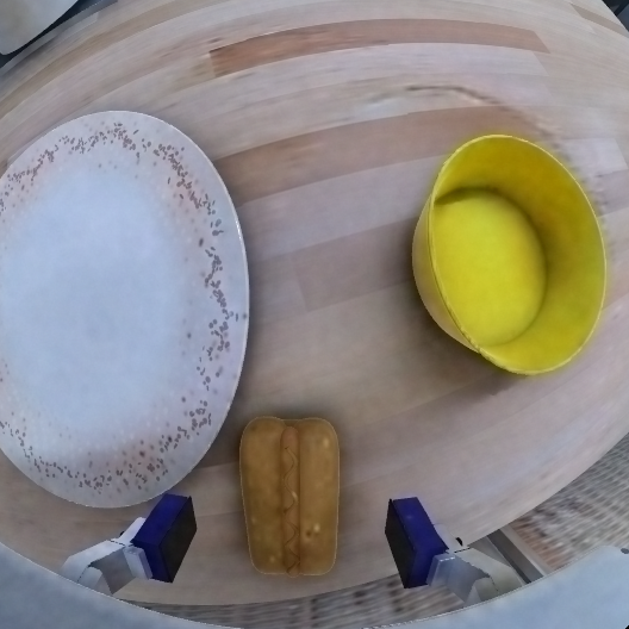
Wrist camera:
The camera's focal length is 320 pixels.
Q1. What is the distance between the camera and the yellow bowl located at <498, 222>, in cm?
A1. 16.8 centimeters, roughly.

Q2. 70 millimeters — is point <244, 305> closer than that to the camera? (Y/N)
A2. N

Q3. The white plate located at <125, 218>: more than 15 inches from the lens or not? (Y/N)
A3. N

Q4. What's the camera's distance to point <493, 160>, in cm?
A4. That's 14.0 centimeters.

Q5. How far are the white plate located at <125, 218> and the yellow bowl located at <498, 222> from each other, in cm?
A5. About 22.7 centimeters, straight-line.

